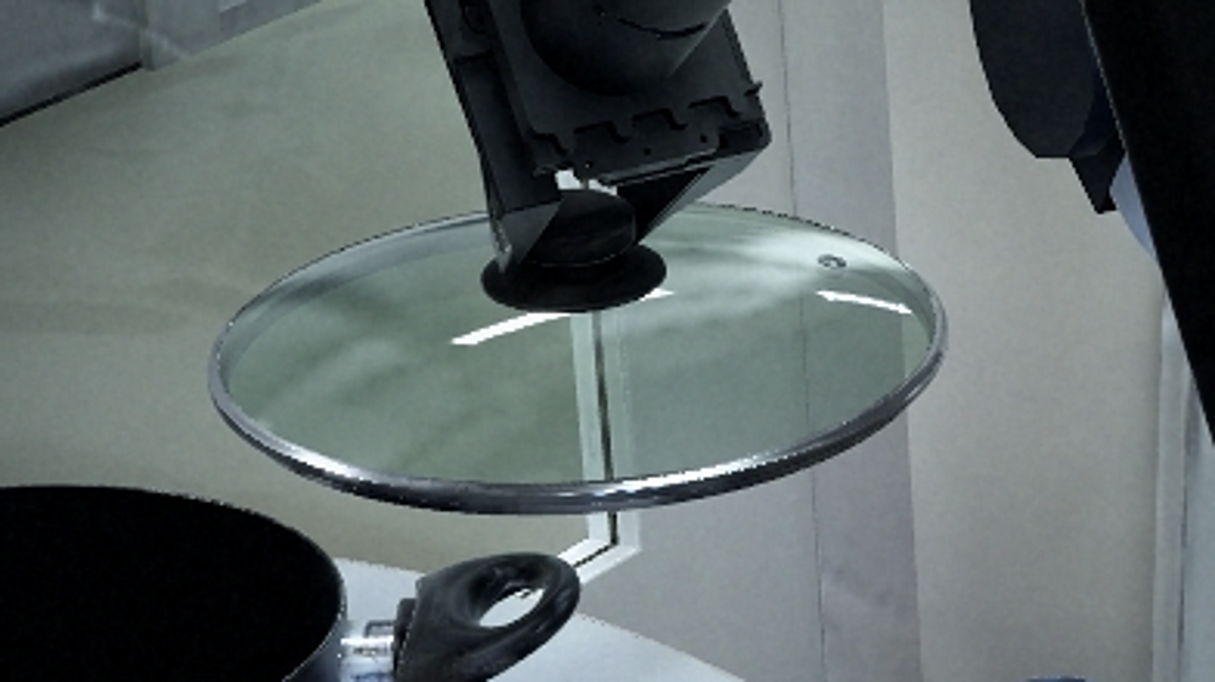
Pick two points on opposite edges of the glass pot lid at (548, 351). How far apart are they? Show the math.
Physical size ≈ 24.6 cm
Endpoints: (210, 351), (945, 351)
Apparent size = 945 - 210 = 735 px
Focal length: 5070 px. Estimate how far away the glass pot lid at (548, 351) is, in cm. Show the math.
Distance from the camera = focal length · physical size / apparent size = 5070 · 24.6 / 735 = 169.7 cm
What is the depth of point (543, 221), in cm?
162.6
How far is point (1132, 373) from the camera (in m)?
2.990
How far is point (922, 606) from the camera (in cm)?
314.4
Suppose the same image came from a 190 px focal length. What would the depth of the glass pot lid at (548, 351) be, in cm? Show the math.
Distance from the camera = focal length · physical size / apparent size = 190 · 24.6 / 735 = 6.4 cm
